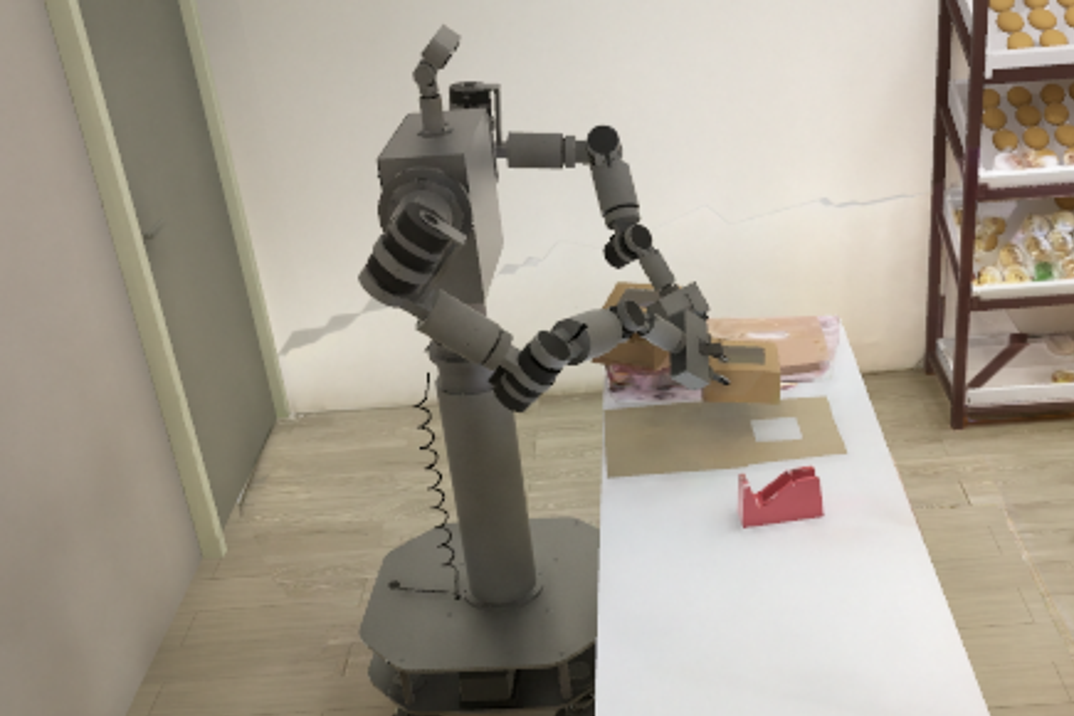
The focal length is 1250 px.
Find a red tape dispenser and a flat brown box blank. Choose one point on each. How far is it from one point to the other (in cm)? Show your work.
Red tape dispenser: at (798, 487), depth ≈ 235.0 cm
Flat brown box blank: at (643, 430), depth ≈ 272.9 cm
Offset in the image plane ≈ 30.3 cm
Depth offset = 272.9 - 235.0 = 37.9 cm
Straight-line distance = sqrt(offset in the image plane^2 + depth offset^2) = sqrt(30.3^2 + 37.9^2) = 48.5 cm
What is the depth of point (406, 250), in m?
2.06
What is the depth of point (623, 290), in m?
2.95
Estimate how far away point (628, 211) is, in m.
2.74
